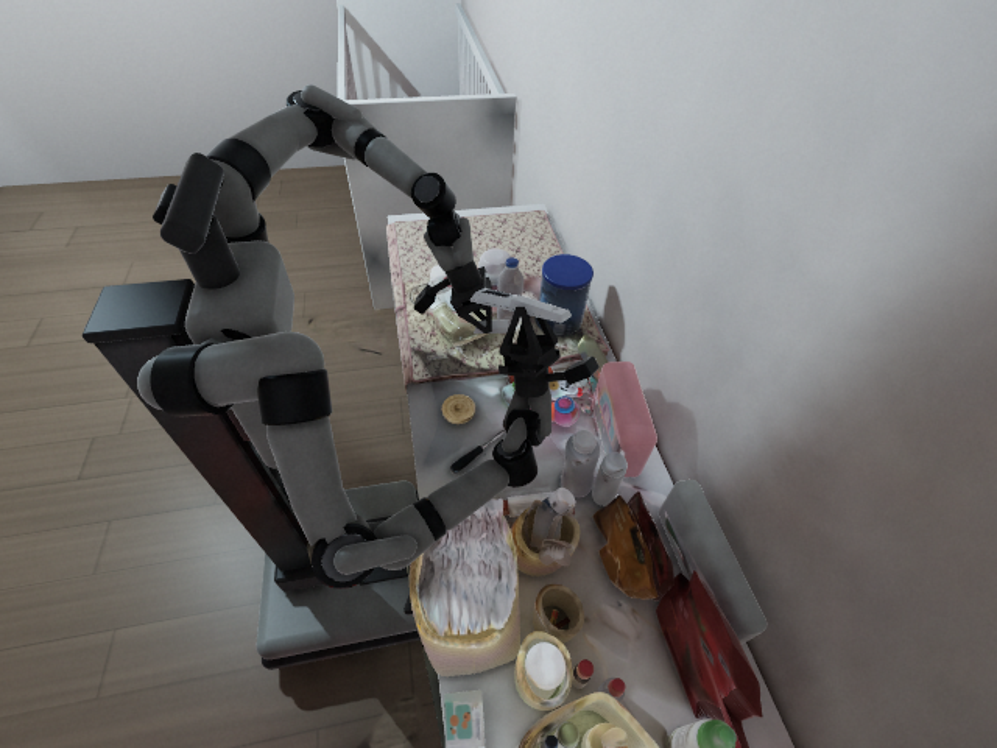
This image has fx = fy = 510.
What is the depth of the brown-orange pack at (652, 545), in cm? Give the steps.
Actual size ≈ 17.3 cm
Edge pixels: (638, 491), (665, 591)
Size in pixels = √((665 − 638)² + (591 − 491)²) = 104 px
Depth = focal length × actual size / size in pixels = 510 × 17.3 / 104 = 84.8 cm
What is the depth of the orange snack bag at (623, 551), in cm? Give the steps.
Actual size ≈ 17.4 cm
Edge pixels: (605, 506), (643, 599)
Size in pixels = √((643 − 605)² + (599 − 506)²) = 100 px
Depth = focal length × actual size / size in pixels = 510 × 17.4 / 100 = 88.7 cm
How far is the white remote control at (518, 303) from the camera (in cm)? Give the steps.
Actual size ≈ 15.8 cm
Edge pixels: (475, 293), (571, 316)
Size in pixels = √((571 − 475)² + (316 − 293)²) = 99 px
Depth = focal length × actual size / size in pixels = 510 × 15.8 / 99 = 81.4 cm
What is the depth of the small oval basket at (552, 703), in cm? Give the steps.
Actual size ≈ 8.5 cm
Edge pixels: (514, 670), (571, 670)
Size in pixels = 571 − 514 = 57 px
Depth = focal length × actual size / size in pixels = 510 × 8.5 / 57 = 76.1 cm
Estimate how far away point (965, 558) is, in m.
0.500
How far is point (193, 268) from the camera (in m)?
0.698
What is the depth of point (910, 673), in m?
0.577
